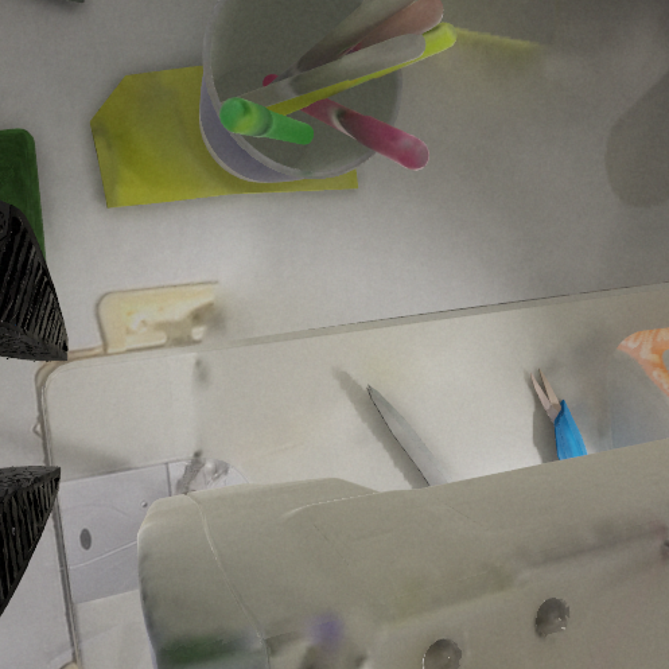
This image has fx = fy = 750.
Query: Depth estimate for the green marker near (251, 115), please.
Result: 28.2 cm
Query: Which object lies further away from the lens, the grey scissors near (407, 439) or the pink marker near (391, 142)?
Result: The grey scissors
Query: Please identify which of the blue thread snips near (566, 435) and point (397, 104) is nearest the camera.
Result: Point (397, 104)
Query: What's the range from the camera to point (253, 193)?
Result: 39.4 cm
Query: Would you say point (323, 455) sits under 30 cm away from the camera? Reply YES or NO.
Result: NO
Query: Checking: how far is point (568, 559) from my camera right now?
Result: 21.9 cm
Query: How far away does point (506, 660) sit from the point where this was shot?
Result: 21.0 cm
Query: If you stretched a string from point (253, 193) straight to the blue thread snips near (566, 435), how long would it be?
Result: 24.1 cm
